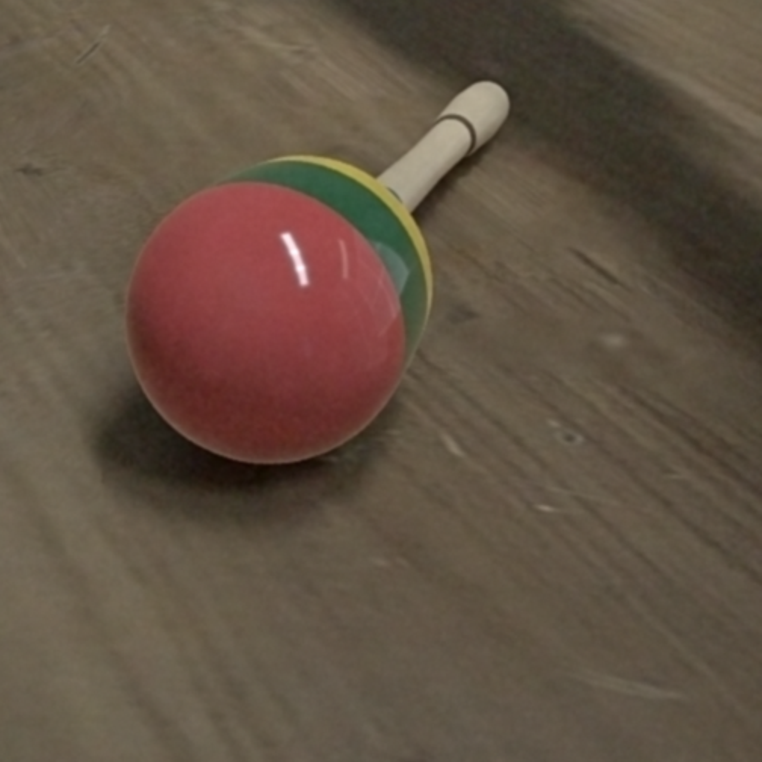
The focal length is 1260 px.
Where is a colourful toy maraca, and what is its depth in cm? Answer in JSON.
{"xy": [272, 327], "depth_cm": 22.0}
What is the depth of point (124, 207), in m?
0.343
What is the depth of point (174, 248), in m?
0.230
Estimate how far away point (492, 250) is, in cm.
32.7
